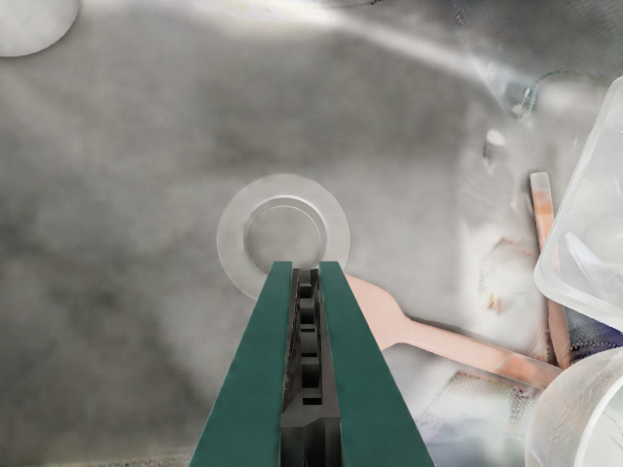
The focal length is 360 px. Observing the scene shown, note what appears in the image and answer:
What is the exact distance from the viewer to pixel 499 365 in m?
0.23

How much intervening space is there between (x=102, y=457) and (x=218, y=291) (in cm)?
11.0

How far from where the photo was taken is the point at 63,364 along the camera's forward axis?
0.676 ft

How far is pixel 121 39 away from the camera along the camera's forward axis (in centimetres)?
23.4

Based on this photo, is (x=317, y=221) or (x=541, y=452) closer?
(x=541, y=452)

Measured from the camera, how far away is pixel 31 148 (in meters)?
0.22

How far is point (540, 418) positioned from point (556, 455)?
0.076ft

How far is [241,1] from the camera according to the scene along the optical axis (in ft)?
0.81

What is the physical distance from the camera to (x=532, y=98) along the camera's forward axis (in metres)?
0.26

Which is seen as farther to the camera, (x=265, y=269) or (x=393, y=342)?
(x=265, y=269)

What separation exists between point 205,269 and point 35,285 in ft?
0.32

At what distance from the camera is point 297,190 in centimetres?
23.5

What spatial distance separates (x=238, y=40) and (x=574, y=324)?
0.30 meters

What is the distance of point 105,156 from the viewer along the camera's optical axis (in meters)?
0.22

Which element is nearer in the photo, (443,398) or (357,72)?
(443,398)

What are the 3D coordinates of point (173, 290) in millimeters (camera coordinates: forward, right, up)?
(218, -83, -34)

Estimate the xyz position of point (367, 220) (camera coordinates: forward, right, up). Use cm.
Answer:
(23.8, 3.7, 0.9)
